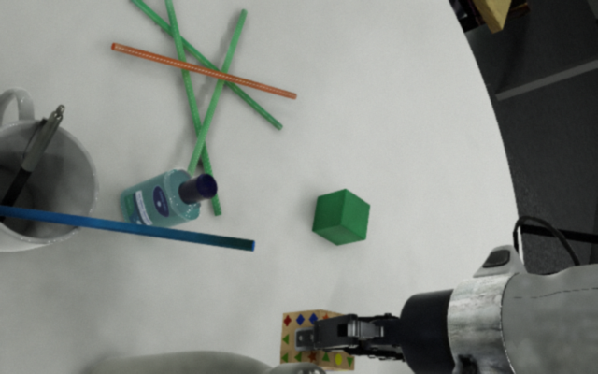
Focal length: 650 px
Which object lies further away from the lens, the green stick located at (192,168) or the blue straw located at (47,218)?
the green stick
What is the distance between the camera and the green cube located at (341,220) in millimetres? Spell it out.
seven hundred eighty-seven millimetres
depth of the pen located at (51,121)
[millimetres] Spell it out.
four hundred seventy-eight millimetres
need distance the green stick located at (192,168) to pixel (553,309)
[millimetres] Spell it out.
three hundred seventy-seven millimetres
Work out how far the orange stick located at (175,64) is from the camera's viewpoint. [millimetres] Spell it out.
six hundred ninety-one millimetres
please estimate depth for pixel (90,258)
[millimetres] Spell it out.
five hundred ninety-five millimetres
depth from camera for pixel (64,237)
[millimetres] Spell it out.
four hundred seventy-eight millimetres
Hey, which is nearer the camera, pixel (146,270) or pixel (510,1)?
pixel (146,270)
